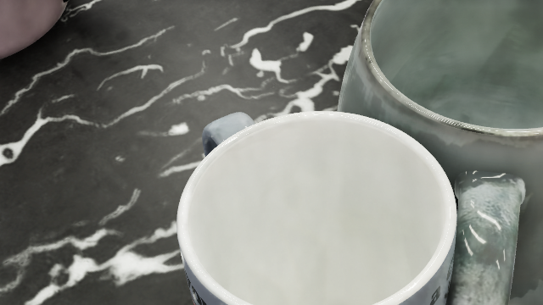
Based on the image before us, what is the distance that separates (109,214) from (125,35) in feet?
0.32

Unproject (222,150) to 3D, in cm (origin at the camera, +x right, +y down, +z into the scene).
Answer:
(-1.3, -0.1, 27.2)

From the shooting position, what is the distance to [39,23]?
432mm

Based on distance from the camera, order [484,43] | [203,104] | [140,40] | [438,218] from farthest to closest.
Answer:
[140,40] > [203,104] > [484,43] > [438,218]

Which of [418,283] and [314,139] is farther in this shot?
[314,139]

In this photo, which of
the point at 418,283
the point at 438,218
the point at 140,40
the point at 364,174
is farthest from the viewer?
the point at 140,40

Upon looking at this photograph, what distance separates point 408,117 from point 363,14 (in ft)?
0.55

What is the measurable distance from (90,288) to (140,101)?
0.296ft

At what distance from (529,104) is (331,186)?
0.11 meters

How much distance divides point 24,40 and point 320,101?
12.5 centimetres

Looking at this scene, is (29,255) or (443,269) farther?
(29,255)

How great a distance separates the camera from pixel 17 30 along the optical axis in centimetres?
42.4

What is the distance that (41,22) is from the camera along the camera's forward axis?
0.43 meters

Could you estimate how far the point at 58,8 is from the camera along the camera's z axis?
44.0 centimetres

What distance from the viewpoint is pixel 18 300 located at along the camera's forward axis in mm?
353

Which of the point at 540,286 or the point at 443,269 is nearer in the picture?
the point at 443,269

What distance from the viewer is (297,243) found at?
309 millimetres

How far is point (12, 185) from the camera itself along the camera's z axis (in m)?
0.39

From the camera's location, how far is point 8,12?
1.367 ft

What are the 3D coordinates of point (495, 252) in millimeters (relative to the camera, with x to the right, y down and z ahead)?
(55, 25, 259)

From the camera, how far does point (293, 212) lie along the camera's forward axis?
30.1cm

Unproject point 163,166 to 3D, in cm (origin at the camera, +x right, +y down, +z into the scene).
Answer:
(-4.0, 0.5, 39.0)

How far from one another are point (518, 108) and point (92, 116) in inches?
6.40
